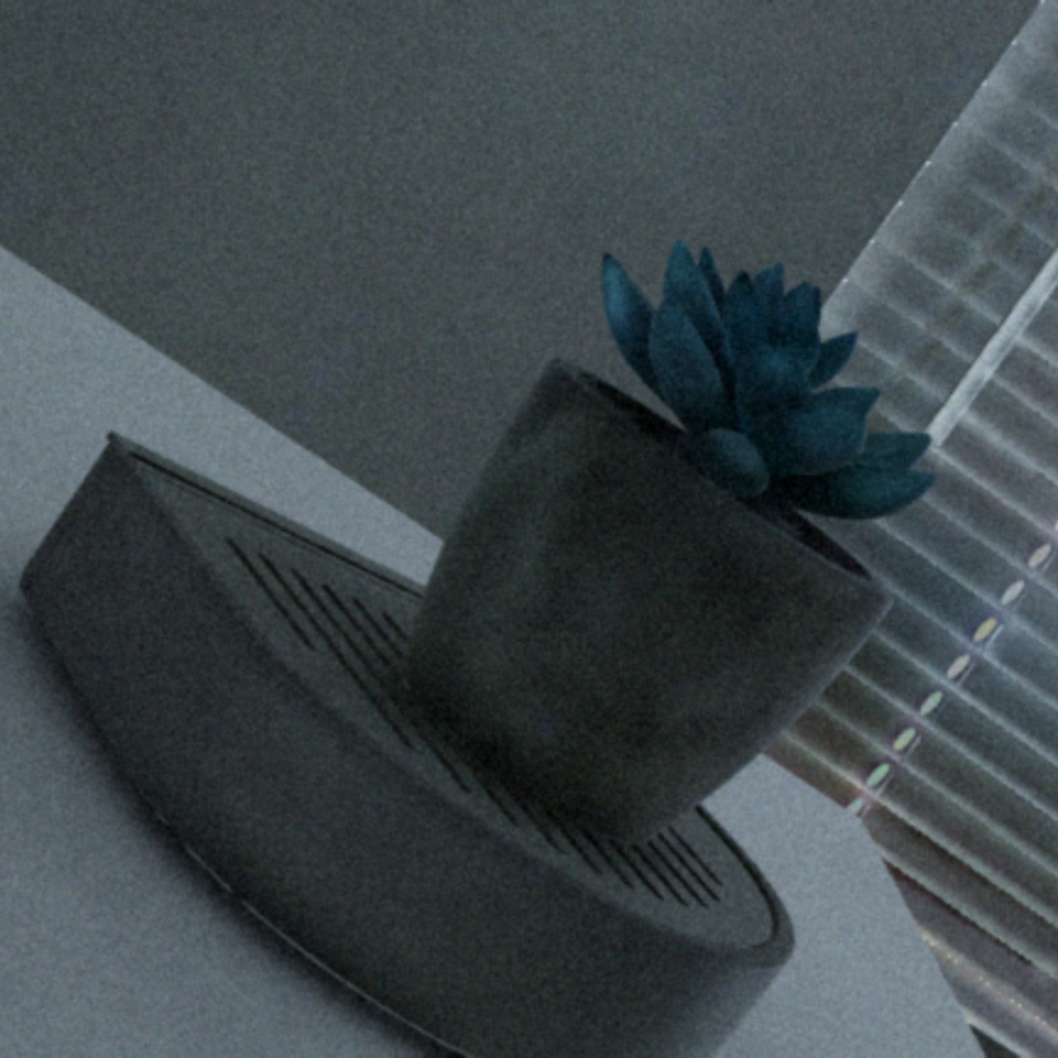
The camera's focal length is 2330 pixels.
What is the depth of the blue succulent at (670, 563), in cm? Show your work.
Real size ≈ 8.0 cm
Opposite edges: (534, 800), (820, 304)
Apparent size = sqrt((820 - 534)^2 + (800 - 304)^2) = 573 px
Depth = focal length * real size / apparent size = 2330 * 8.0 / 573 = 32.5 cm
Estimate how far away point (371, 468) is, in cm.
102.3
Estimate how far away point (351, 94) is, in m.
0.993
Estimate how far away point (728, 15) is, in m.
0.989
